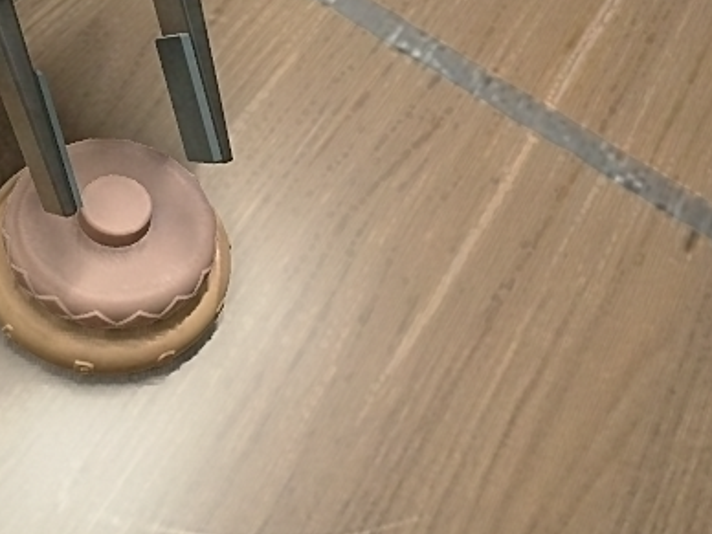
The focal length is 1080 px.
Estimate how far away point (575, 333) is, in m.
0.437
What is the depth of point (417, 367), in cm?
41.2
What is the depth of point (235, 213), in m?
0.432
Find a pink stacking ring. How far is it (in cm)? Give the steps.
Pixel: (167, 241)
Opposite edges: (7, 200), (210, 267)
Size in the image = sqrt((210 - 7)^2 + (267 - 200)^2) = 214 px
True size: about 7.4 cm
Distance from the camera = focal length * true size / size in the image = 1080 * 7.4 / 214 = 37.3 cm
